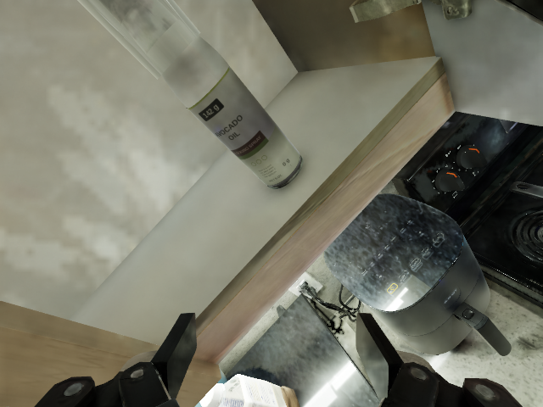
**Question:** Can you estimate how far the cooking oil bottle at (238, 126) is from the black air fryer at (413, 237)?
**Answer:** 46.1 cm

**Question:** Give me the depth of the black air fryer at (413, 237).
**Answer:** 51.6 cm

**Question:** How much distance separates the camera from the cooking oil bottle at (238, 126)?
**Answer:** 22.2 cm

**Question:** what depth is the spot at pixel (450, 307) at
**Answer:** 49.9 cm

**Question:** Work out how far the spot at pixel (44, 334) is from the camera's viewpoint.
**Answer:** 16.9 cm

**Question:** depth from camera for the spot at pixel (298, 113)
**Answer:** 36.1 cm

